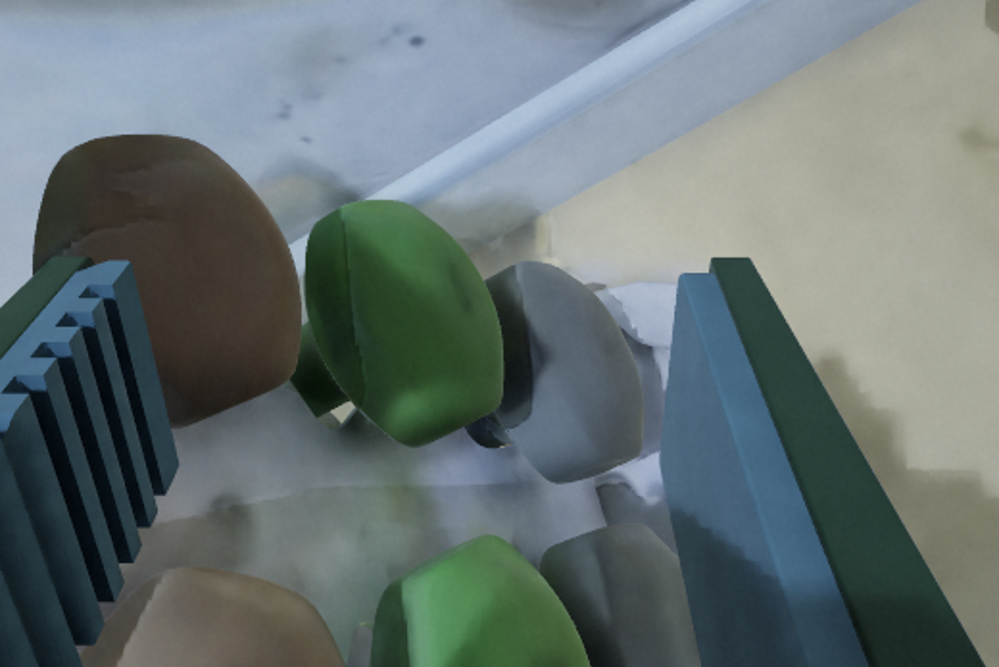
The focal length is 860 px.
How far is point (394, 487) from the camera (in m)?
0.279
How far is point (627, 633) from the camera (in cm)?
27.5
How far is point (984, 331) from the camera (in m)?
0.359
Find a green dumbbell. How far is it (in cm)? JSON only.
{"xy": [379, 327], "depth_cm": 24.6}
